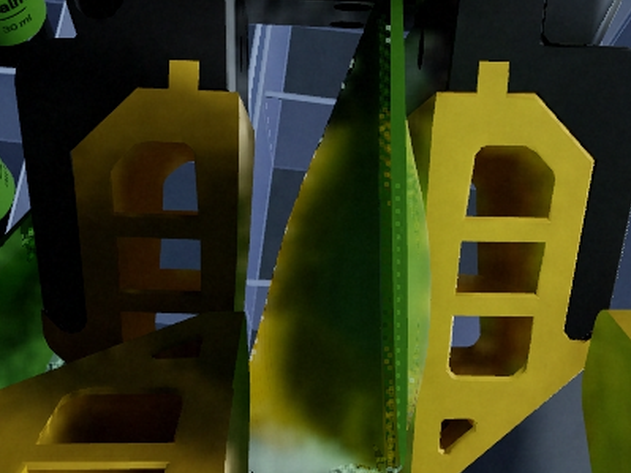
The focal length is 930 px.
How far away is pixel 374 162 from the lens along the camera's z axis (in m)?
0.080

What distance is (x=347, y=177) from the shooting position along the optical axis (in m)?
0.084

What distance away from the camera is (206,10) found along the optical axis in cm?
11.1

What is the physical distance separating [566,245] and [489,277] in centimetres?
3.2

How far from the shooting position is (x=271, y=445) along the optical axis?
126 mm

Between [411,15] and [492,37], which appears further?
[411,15]

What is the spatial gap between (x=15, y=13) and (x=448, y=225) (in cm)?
24.8

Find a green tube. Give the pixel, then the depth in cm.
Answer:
(364, 238), 7.9 cm

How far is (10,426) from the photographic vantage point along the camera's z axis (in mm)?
76

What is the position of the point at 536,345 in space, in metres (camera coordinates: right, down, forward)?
(0.030, 0.015, 0.126)

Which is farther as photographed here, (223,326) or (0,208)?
(0,208)

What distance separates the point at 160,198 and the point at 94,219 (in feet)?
0.143

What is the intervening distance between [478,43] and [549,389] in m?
0.049

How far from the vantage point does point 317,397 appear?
3.38 inches

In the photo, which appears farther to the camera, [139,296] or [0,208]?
[0,208]

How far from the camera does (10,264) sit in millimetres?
177

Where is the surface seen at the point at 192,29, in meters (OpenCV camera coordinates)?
(-0.015, -0.025, 0.111)

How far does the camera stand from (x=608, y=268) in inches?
4.78
